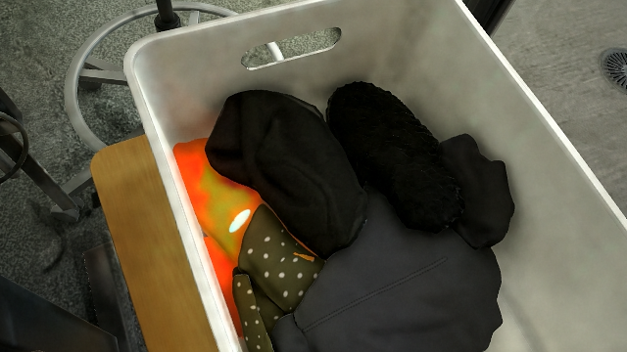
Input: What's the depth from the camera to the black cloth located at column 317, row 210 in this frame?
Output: 37.4cm
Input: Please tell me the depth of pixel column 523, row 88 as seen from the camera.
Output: 36.4cm
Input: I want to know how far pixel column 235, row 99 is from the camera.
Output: 43.2cm
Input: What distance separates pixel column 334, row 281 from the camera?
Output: 36.8cm
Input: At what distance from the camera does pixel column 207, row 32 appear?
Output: 35.6cm
